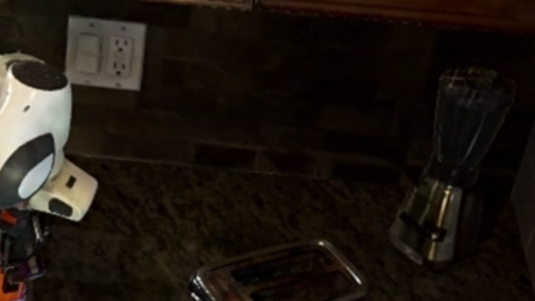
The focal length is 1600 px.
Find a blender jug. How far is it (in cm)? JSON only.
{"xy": [464, 123], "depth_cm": 224.0}
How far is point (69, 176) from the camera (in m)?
1.961
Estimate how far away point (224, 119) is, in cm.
248.3
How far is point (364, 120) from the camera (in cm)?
247.3
